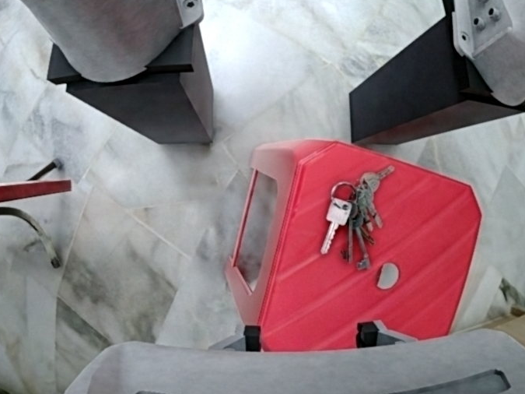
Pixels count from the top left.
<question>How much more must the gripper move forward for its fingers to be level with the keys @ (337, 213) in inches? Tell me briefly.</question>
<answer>5.5 inches from the fingertips.</answer>
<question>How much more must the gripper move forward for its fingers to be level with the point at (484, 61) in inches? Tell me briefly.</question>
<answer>5.1 inches from the fingertips.</answer>
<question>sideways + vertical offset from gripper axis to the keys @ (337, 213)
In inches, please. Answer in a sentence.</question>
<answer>You'd go 1.7 inches right and 2.4 inches up.</answer>
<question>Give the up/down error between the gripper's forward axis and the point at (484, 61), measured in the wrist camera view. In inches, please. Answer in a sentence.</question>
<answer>Offset is 9.8 inches up.</answer>
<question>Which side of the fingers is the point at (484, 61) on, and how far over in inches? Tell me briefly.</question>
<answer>Looks like 9.6 inches right.</answer>
